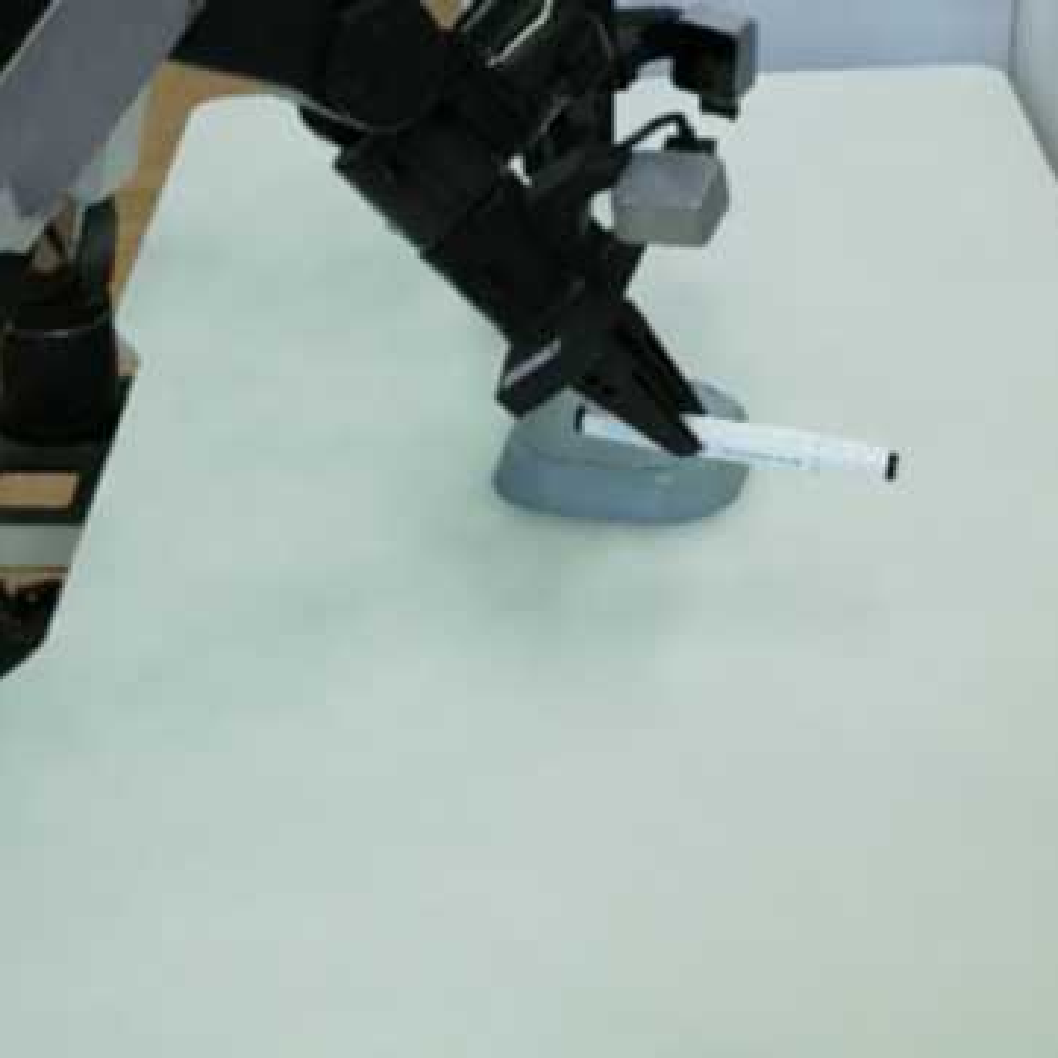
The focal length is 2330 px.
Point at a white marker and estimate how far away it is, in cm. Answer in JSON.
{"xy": [768, 448], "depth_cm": 106.7}
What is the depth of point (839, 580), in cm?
111.8
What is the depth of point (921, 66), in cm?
171.7
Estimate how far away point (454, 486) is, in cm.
122.5
